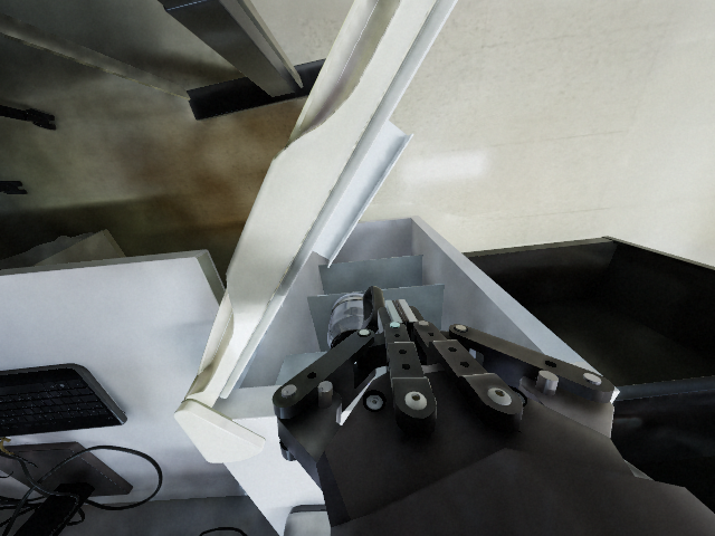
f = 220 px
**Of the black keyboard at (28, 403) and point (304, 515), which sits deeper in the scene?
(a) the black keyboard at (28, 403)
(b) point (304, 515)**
(a)

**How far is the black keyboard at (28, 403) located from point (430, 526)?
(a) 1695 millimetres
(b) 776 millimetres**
(b)

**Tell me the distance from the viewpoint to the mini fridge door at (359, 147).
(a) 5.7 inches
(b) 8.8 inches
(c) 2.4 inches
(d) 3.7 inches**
(a)

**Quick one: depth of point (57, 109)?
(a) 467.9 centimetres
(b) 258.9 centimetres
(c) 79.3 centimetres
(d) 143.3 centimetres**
(c)

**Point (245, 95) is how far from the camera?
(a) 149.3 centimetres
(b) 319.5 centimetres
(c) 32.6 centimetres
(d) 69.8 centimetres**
(d)

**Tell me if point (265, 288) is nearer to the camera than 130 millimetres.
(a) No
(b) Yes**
(a)

